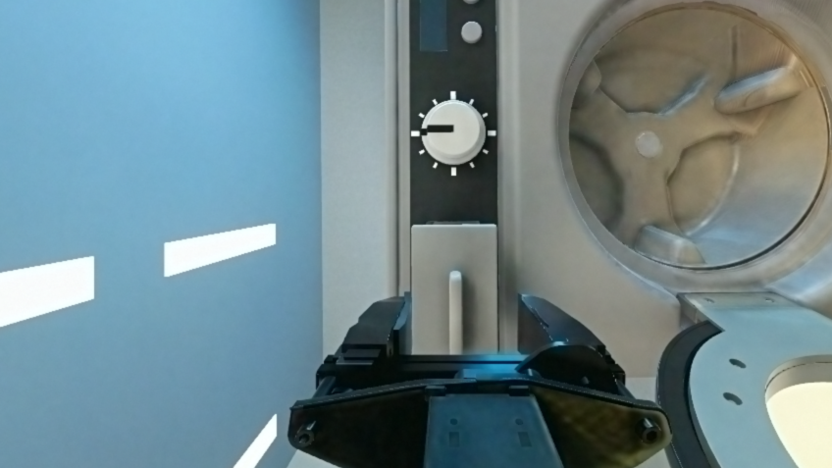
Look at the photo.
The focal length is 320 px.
The horizontal offset in the image from the tool tip to the white washing machine dial is 0.005 metres left.
The horizontal offset in the image from the tool tip to pixel (599,211) is 0.164 metres right.
The horizontal offset in the image from the tool tip to pixel (767,155) is 0.321 metres right.
The white washing machine dial lies ahead of the gripper tips, along the gripper axis, by 0.086 metres.
The camera sees pixel (767,155) at a depth of 0.329 metres.
